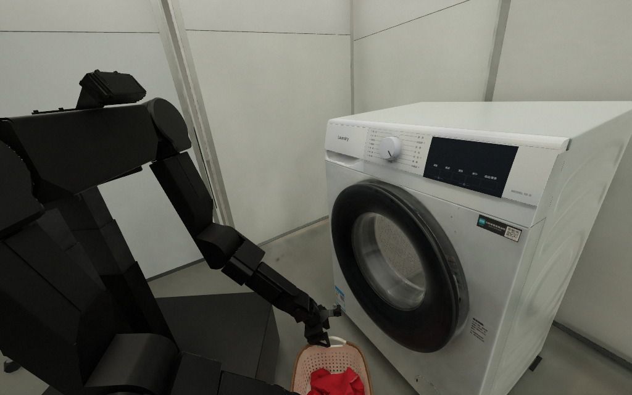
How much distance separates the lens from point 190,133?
4.015 ft

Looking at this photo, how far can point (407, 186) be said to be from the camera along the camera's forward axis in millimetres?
584

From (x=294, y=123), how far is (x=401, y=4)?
758mm

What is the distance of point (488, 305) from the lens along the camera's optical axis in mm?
486

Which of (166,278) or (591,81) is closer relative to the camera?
(591,81)

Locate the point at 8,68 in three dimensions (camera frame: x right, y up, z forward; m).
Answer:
(-1.081, 0.453, 0.870)

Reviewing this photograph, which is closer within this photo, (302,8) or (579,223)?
(579,223)

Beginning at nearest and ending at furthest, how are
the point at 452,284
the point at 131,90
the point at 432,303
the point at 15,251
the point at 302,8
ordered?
1. the point at 15,251
2. the point at 131,90
3. the point at 452,284
4. the point at 432,303
5. the point at 302,8

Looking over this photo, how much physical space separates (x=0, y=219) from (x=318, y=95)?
1.399 meters

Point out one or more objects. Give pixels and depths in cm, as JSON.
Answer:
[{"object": "white washing machine", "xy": [492, 221], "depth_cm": 43.6}]

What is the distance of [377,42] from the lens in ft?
4.439

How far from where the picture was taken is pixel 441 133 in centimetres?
49.9

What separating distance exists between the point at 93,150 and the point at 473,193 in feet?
2.165

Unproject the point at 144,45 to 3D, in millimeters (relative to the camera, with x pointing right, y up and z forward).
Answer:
(-717, 634, 1034)

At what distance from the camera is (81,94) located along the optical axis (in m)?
0.381

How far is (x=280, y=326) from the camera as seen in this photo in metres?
1.099

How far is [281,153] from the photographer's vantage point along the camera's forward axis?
4.747 ft

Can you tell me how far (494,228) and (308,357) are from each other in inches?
28.99
